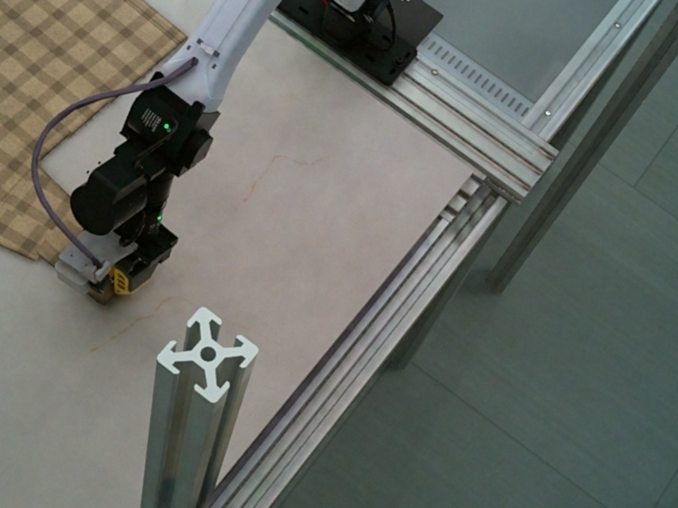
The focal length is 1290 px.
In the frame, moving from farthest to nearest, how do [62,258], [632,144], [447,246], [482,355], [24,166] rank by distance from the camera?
1. [632,144]
2. [482,355]
3. [447,246]
4. [24,166]
5. [62,258]

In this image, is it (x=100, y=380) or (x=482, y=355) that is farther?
(x=482, y=355)

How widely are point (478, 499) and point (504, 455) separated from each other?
0.098 m

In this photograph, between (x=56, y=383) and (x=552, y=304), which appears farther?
(x=552, y=304)

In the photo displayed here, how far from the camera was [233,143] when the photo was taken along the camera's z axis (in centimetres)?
162.0

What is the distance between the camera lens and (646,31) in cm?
277.0

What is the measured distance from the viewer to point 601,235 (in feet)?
8.339

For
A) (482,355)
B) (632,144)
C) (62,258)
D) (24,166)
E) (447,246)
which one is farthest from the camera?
(632,144)

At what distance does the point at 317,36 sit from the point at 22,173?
431 mm

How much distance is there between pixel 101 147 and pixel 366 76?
0.364 metres

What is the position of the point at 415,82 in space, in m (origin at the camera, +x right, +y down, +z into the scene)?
(0.102, -0.229, 1.716)

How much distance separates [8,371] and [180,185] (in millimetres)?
311

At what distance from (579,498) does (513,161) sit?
34.03 inches

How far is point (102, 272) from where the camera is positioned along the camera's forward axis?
1357 millimetres

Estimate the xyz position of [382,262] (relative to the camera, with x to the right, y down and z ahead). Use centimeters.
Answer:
(5.4, 1.0, 158.6)

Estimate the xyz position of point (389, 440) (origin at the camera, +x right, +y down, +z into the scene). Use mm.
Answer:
(89, 334, 2293)

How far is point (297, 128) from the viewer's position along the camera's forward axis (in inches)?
64.74

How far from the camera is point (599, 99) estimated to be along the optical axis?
8.779ft

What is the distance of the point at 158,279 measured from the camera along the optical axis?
60.10 inches

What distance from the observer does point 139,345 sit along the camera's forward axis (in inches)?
58.62

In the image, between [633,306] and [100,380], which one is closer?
[100,380]

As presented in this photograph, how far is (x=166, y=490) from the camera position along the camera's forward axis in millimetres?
703

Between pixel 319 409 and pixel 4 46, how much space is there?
60.5 cm
